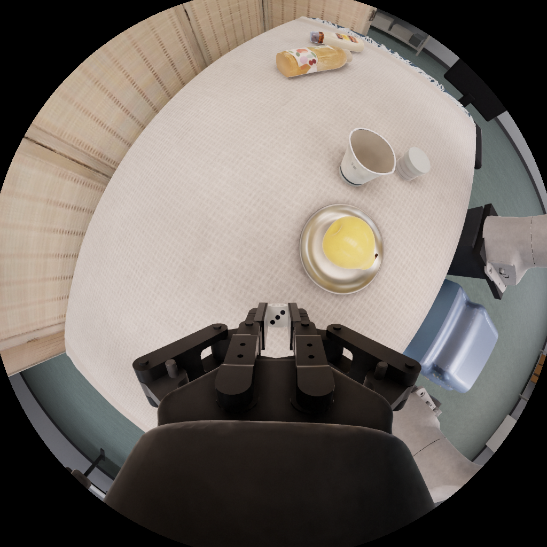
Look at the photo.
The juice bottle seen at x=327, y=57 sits 217 mm from the camera.
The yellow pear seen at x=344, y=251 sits 231 mm from the camera.
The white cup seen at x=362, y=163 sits 276 mm from the camera.
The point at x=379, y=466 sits 16 mm from the camera.
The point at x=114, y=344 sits 318 mm from the camera.
